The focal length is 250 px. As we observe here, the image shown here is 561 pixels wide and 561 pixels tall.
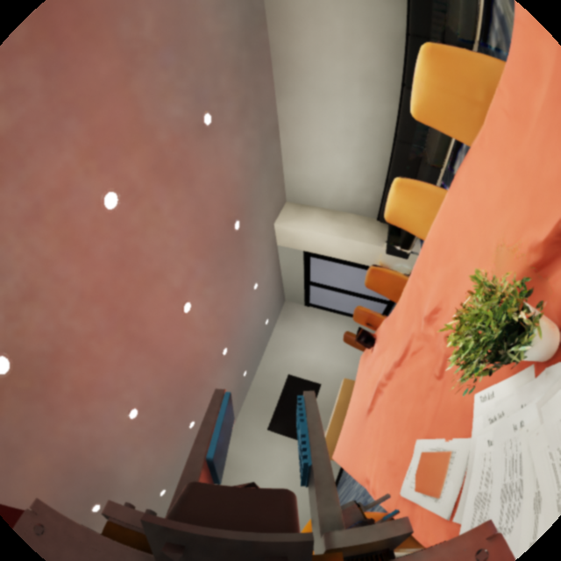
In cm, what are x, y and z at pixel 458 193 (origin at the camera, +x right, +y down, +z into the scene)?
(78.0, -38.3, 87.1)

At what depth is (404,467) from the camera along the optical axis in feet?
2.240

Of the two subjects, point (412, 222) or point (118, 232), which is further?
point (118, 232)

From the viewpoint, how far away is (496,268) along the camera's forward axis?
0.451m

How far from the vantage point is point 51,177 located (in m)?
0.911

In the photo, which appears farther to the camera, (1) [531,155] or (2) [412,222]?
(2) [412,222]

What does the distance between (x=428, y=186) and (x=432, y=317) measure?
69.4 centimetres

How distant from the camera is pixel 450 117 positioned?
27.13 inches

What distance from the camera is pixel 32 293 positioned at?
95.7 centimetres

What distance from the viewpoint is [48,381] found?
42.53 inches

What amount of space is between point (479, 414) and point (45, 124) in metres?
2.119

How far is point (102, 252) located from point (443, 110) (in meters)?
2.077

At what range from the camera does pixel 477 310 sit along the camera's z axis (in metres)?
0.307

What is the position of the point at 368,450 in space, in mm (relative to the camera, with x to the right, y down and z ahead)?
(534, 1033, 1220)

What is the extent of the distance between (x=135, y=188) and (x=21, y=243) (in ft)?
3.068

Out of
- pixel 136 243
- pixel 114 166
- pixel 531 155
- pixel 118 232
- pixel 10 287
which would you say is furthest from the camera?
pixel 136 243

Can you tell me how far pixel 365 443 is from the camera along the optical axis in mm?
1344

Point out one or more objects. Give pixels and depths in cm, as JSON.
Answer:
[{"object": "green plant", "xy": [535, 342], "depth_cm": 24.8}, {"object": "orange book", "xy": [437, 468], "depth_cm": 46.9}]
